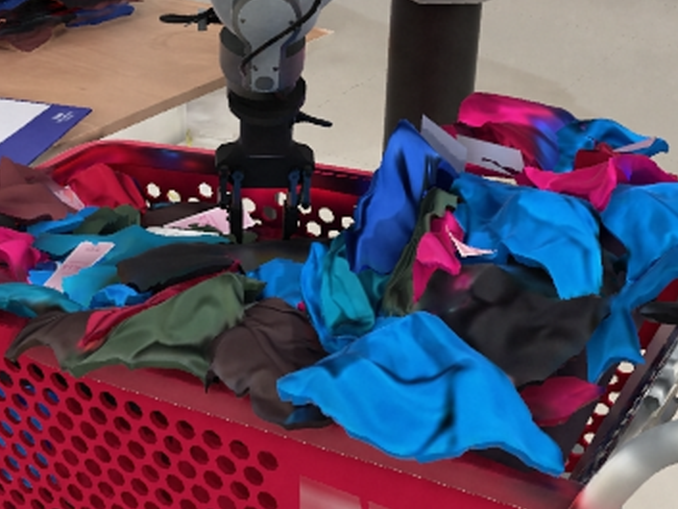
**What depth does the camera see the black garment near x=181, y=264 at?
[A] 116.1 cm
[B] 80.2 cm
[C] 167.9 cm**
A

**Tell me how far into the scene the blue clipboard near x=2, y=127 sits, measured from the camera.
[A] 173.7 cm
[B] 322.2 cm**
A

**distance the dark green garment near x=177, y=319 and the blue garment near x=454, y=396
[A] 27.6 cm
[B] 14.9 cm**
A

**Guess how far the dark green garment near x=177, y=319 is from the lens.
[A] 105.6 cm
[B] 49.8 cm**
A

**How far does the camera sit from the blue garment near x=454, y=396?
[A] 43.8 cm
[B] 21.6 cm
[C] 10.6 cm
[D] 88.9 cm**
D

**Depth to the point at x=469, y=490, please.
[A] 400.5 cm
[B] 93.4 cm
[C] 193.4 cm
[D] 829.6 cm**
B

